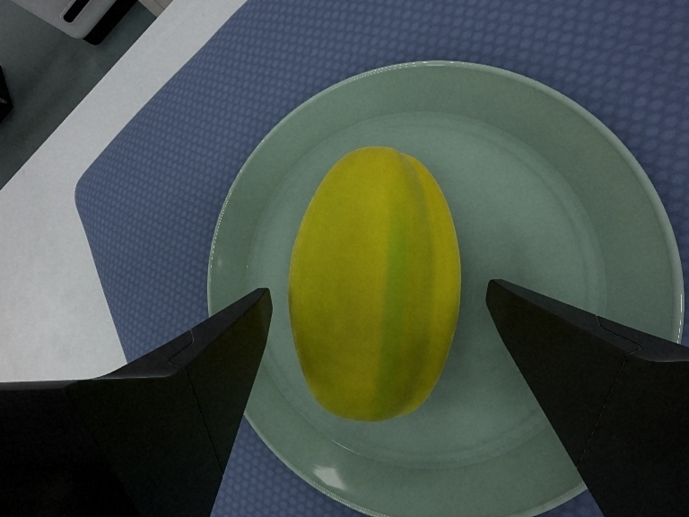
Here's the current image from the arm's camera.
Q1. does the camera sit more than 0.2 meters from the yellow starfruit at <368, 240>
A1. No.

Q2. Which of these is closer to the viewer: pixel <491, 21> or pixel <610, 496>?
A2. pixel <610, 496>

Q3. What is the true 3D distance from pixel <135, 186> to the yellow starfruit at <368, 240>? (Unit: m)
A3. 0.216

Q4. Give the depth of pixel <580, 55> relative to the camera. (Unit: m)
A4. 0.131

